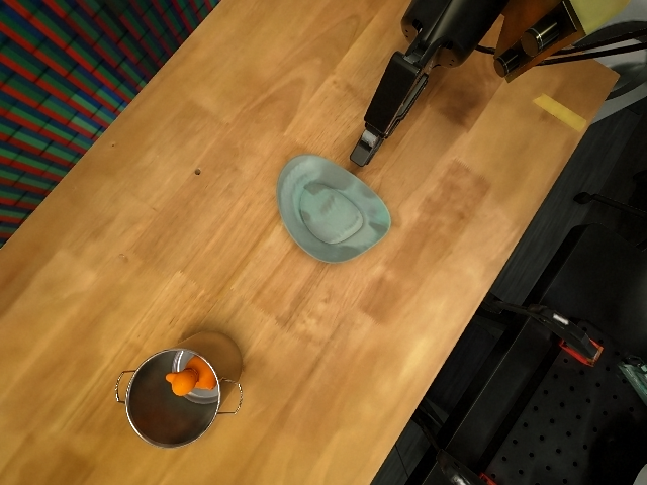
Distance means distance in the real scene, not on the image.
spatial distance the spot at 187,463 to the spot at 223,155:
42.0 cm
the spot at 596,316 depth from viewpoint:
29.5 cm
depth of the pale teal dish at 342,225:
29.5 cm
